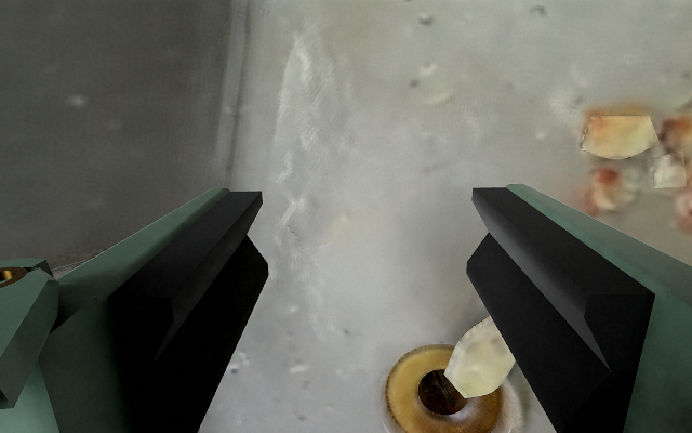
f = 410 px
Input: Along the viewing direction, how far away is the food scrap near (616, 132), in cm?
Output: 16.0cm
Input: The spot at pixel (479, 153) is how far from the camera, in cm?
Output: 17.7cm
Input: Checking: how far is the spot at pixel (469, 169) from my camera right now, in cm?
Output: 17.9cm
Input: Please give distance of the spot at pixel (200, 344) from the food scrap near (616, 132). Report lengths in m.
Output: 0.168m
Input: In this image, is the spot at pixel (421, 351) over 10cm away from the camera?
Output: yes
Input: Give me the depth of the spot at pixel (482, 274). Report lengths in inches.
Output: 3.5in
